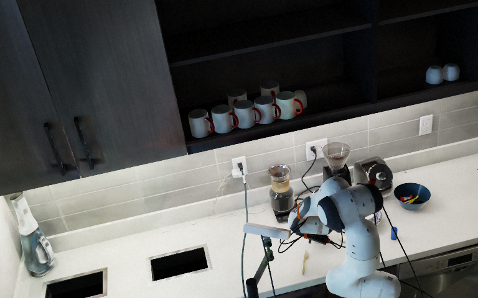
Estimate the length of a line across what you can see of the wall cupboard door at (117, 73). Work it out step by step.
Actual size ≈ 43.4 cm
Edge pixels: (49, 89), (167, 63)
Apparent size = √((167 - 49)² + (89 - 63)²) = 121 px
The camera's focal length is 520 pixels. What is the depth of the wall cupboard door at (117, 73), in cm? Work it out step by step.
Depth = focal length · actual size / apparent size = 520 · 43.4 / 121 = 186.5 cm
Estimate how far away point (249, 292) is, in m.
1.492
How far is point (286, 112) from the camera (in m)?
2.145
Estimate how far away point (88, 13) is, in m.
1.745
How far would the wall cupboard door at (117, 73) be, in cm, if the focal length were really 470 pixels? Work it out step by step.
Depth = focal length · actual size / apparent size = 470 · 43.4 / 121 = 168.6 cm
